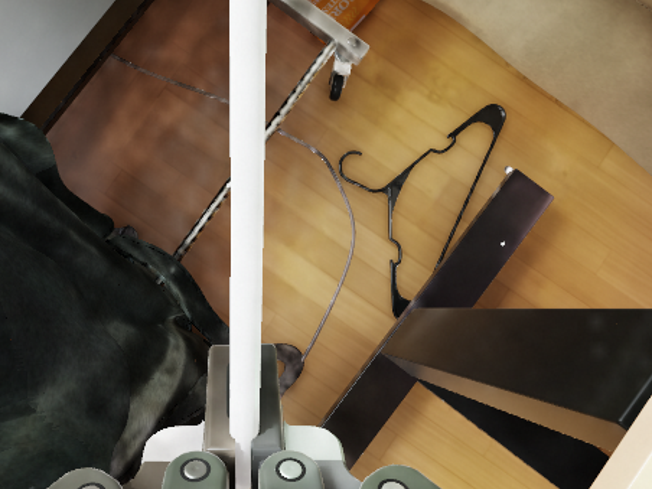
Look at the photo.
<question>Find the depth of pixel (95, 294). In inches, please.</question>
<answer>26.1 inches</answer>
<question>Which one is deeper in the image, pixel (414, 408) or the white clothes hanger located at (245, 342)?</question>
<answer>pixel (414, 408)</answer>
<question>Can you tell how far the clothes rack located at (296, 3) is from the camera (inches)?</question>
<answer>37.1 inches</answer>
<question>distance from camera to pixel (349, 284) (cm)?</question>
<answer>103.7 centimetres</answer>
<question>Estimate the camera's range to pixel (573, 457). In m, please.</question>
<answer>0.972 metres</answer>
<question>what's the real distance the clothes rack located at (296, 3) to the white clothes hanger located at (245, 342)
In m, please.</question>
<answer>0.914 metres</answer>
